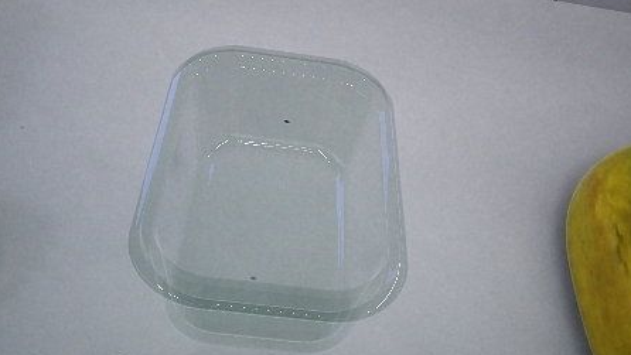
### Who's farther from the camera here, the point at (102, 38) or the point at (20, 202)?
point at (102, 38)

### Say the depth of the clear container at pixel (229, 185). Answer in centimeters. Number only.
32.3

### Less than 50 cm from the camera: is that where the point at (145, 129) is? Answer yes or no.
yes

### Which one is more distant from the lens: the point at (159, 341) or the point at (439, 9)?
point at (439, 9)

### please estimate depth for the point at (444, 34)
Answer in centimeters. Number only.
45.3

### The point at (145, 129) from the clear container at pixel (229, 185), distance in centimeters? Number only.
5.9

